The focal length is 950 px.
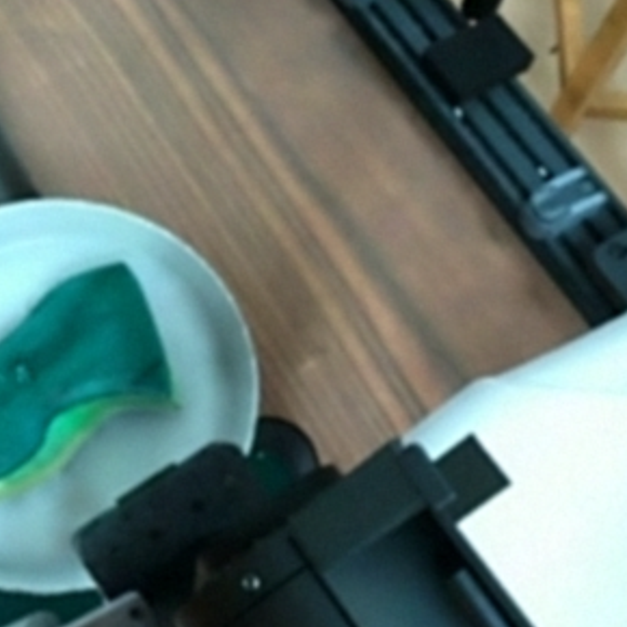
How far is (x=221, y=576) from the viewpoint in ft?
0.545

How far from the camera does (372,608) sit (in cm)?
16.0

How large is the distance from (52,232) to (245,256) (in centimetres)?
15.4

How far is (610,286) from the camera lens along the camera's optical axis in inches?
22.17

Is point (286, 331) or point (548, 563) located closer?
point (548, 563)

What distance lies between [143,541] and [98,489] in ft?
0.386

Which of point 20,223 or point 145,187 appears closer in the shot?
point 20,223

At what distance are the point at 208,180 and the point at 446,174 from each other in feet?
0.500

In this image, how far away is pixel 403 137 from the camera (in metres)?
0.647

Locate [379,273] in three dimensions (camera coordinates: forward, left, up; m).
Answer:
(0.598, -0.039, 0.023)

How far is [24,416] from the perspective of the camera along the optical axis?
0.395m

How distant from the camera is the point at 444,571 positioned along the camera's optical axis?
6.63 inches

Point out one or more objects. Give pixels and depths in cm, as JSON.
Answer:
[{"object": "green sponge", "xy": [50, 375], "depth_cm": 40.2}]

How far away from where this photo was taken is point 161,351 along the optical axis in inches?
16.45

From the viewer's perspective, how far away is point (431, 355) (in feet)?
1.898

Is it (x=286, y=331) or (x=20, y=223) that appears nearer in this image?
(x=20, y=223)

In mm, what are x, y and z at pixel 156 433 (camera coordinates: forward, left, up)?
(437, 73, -56)

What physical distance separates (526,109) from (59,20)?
1.025 feet
